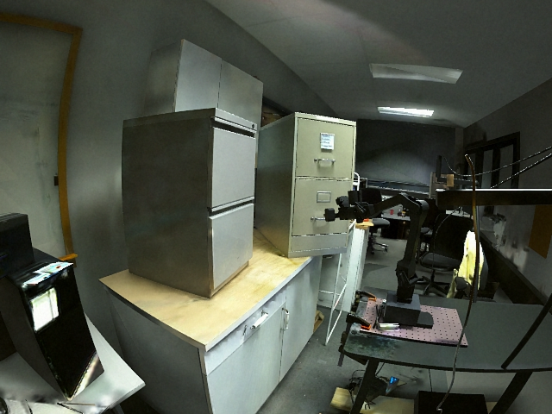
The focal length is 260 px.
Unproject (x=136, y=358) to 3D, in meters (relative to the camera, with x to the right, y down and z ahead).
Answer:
(-0.634, 0.689, 0.916)

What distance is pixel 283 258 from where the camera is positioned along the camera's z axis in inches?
54.27

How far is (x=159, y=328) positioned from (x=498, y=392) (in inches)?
85.99

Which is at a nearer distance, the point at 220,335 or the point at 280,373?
the point at 220,335

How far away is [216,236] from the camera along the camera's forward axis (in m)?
0.887

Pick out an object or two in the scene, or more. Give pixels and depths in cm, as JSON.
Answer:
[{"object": "grey file cabinet", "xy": [209, 205], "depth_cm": 84.2}, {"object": "computer", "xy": [28, 291], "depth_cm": 41.9}, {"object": "beige file cabinet", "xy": [294, 155], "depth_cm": 128.8}]

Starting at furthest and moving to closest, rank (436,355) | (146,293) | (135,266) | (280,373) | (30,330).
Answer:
(280,373)
(135,266)
(146,293)
(436,355)
(30,330)

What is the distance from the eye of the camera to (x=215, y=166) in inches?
32.80

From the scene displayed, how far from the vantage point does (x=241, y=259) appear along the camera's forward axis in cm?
112.0

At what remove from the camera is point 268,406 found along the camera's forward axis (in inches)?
48.32

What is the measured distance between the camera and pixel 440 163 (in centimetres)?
129.0

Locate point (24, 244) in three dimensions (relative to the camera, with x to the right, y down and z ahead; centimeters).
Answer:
(-73.1, 10.9, 49.2)

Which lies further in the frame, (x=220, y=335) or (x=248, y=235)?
(x=248, y=235)

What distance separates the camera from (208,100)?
1.483 m

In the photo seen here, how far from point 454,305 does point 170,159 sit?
1.443 m

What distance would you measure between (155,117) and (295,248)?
3.106 ft

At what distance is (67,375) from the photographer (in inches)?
19.24

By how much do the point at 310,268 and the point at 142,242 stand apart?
38.53 inches
